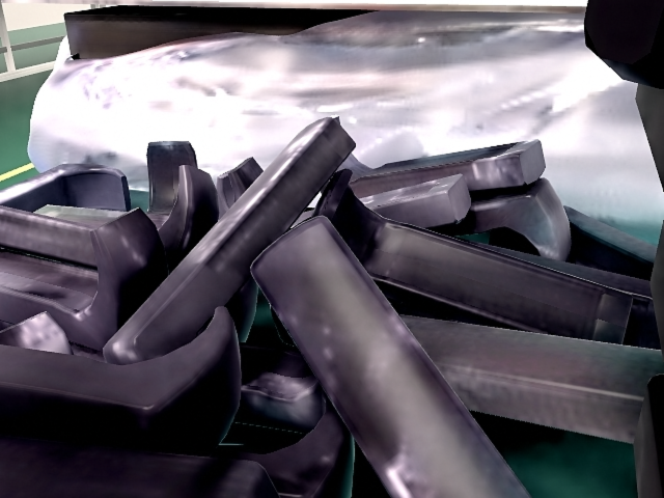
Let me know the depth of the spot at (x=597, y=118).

about 292 mm

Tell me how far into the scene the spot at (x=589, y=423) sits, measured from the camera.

about 142 mm

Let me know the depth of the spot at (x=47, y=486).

about 109 mm

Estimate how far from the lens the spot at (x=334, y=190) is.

about 184 mm

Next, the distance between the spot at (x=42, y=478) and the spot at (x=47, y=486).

about 2 mm

